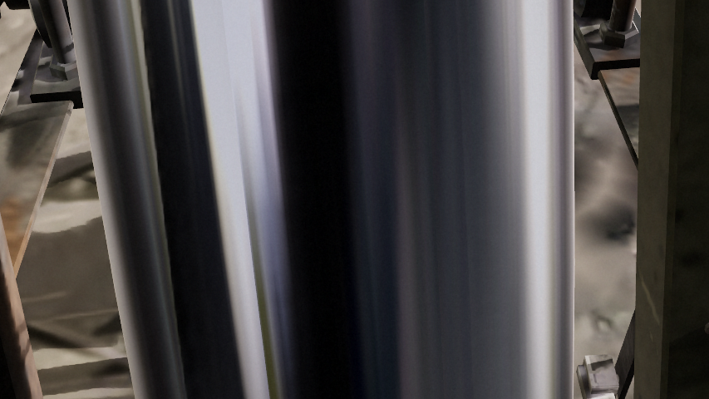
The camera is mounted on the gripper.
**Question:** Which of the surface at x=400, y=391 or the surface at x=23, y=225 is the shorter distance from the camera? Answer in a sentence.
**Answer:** Out of the surface at x=400, y=391 and the surface at x=23, y=225, closest to the camera is the surface at x=400, y=391.

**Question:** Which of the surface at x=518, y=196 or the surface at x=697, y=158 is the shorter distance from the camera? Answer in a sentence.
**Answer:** Out of the surface at x=518, y=196 and the surface at x=697, y=158, closest to the camera is the surface at x=518, y=196.

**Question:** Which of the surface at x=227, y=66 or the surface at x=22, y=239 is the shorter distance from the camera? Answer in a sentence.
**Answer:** Out of the surface at x=227, y=66 and the surface at x=22, y=239, closest to the camera is the surface at x=227, y=66.

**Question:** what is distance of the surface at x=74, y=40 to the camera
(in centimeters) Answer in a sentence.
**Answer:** The depth of the surface at x=74, y=40 is 7.7 cm.

